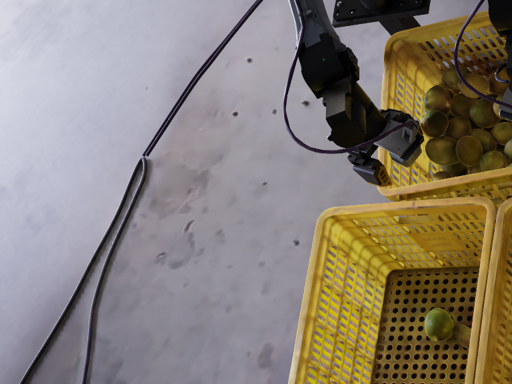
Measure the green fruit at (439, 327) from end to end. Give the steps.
Actual size ≈ 6.2 cm
Opposite edges: (439, 308), (439, 341)
Apparent size = 341 - 308 = 33 px
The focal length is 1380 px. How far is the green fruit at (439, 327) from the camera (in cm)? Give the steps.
Depth = focal length · actual size / apparent size = 1380 · 6.2 / 33 = 259.3 cm
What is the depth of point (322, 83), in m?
2.259
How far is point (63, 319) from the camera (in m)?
3.100
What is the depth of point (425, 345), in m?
2.565
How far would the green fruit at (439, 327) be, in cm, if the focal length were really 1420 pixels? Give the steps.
Depth = focal length · actual size / apparent size = 1420 · 6.2 / 33 = 266.8 cm
